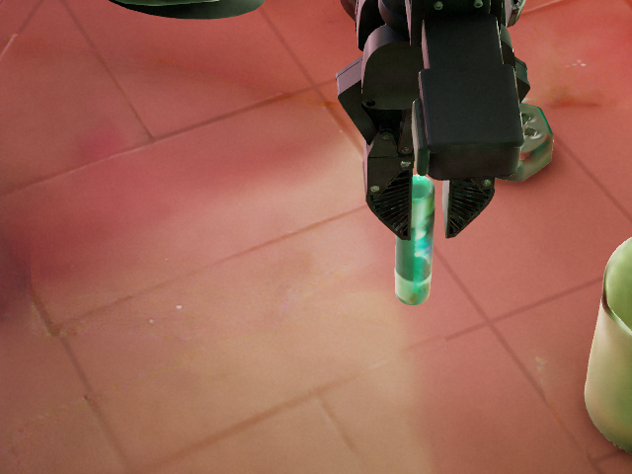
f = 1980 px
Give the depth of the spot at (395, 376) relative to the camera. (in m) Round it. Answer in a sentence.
The distance between the lens and the spot at (395, 376) is 1.2 m.

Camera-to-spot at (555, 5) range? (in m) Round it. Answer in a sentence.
Looking through the camera, the spot at (555, 5) is about 1.4 m away.

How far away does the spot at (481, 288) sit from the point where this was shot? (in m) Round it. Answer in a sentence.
The camera is separated from the spot at (481, 288) by 1.2 m.

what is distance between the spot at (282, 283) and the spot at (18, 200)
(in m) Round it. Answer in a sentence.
The real-world distance between the spot at (282, 283) and the spot at (18, 200) is approximately 0.2 m.

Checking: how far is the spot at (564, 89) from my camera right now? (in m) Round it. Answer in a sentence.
Looking through the camera, the spot at (564, 89) is about 1.4 m away.

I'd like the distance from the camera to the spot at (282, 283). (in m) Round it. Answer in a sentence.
Relative to the camera, the spot at (282, 283) sits at a depth of 1.2 m.

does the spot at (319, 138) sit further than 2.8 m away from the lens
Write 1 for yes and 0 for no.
0

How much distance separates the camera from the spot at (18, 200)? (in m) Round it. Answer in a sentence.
Measured from the camera, the spot at (18, 200) is 1.3 m away.

